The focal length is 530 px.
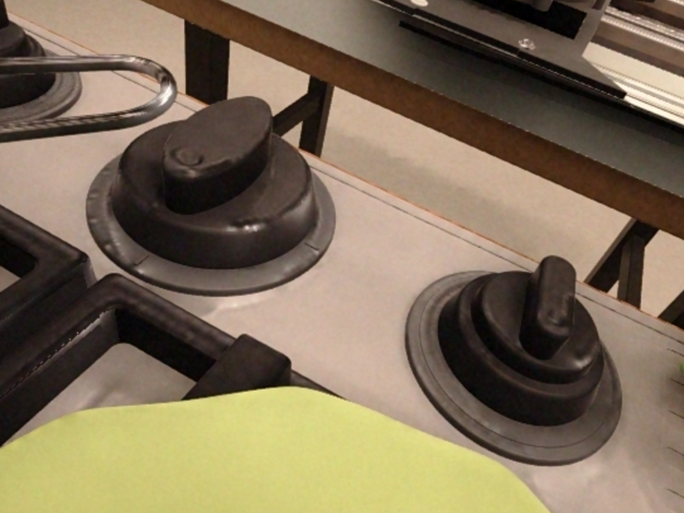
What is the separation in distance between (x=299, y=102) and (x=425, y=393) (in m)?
0.810

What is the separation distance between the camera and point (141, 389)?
0.312 feet

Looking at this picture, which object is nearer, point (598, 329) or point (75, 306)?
point (75, 306)

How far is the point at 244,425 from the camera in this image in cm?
6.0

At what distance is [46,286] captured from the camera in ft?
0.311

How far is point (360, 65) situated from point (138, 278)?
0.662ft

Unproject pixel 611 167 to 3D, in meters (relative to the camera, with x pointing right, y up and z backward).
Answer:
(0.128, 0.042, -0.247)

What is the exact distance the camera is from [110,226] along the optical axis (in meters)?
0.118

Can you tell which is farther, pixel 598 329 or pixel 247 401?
pixel 598 329

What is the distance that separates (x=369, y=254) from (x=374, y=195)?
0.078ft

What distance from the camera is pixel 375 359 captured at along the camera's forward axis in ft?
0.358

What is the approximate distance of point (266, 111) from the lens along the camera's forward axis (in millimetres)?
126

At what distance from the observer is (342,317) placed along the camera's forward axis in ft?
0.378

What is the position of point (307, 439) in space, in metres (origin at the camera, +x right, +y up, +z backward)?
(-0.004, -0.021, -0.061)

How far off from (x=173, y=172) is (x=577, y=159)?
0.691ft

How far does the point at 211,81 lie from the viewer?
58.1 cm
